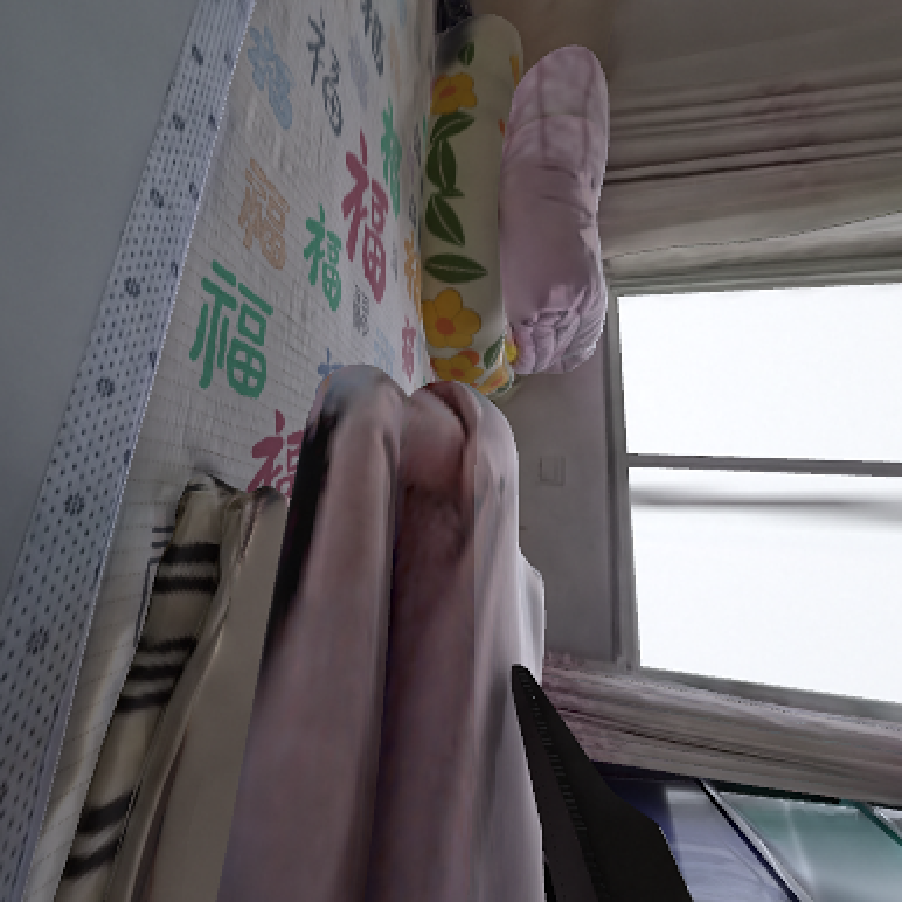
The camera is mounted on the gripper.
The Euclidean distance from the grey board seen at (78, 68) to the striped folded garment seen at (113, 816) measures 36.2 centimetres.
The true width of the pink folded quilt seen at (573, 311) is 21.4 centimetres.
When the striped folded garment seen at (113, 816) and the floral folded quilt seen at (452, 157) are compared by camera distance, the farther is the floral folded quilt.
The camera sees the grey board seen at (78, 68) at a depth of 20.0 centimetres.
